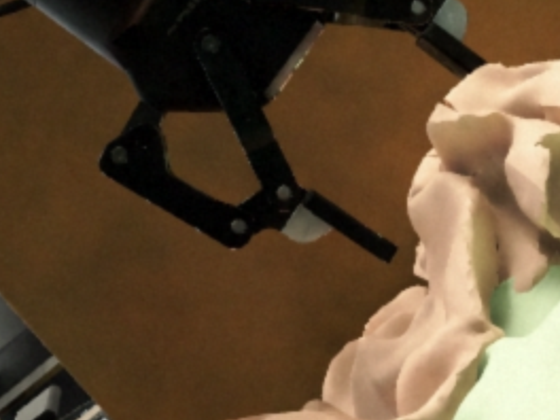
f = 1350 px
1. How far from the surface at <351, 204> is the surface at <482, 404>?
0.265 meters
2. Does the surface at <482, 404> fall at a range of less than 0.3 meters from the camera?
no
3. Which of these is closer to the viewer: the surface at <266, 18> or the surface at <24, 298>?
the surface at <266, 18>
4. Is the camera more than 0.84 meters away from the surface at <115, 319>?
no
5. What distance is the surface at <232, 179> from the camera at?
0.636 meters
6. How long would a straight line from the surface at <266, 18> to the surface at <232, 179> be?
0.177 meters
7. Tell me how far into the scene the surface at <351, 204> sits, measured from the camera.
0.627 meters
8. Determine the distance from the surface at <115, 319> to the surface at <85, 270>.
0.028 meters
